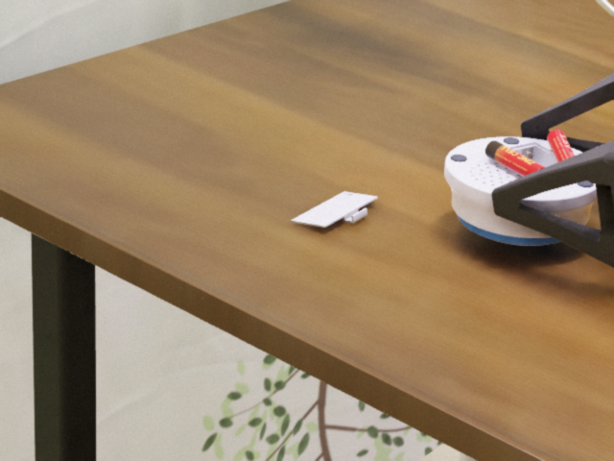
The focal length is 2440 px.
Operator: I want the one farther from the camera, the point at x=505, y=78 or the red battery at x=559, y=138. Answer in a sentence.
Robot: Seen from the camera, of the point at x=505, y=78 and the red battery at x=559, y=138 the further one is the point at x=505, y=78.
Operator: Tell which is farther away: the point at x=466, y=441 or the white battery cover at x=330, y=215. Answer in a sentence.
Robot: Looking at the point at x=466, y=441 and the white battery cover at x=330, y=215, the one further back is the white battery cover at x=330, y=215.
Operator: Find the real distance, not the image one, between the white battery cover at x=330, y=215 and the red battery at x=559, y=138. Roughly is fine. Answer in a sentence.
Robot: The straight-line distance between the white battery cover at x=330, y=215 and the red battery at x=559, y=138 is 14 centimetres.
Operator: Find the real distance, not the image one, between the point at x=350, y=103 and the point at x=301, y=57. Roughly is fine. Answer in a sentence.
Robot: distance from the point at x=350, y=103 to the point at x=301, y=57 is roughly 9 centimetres
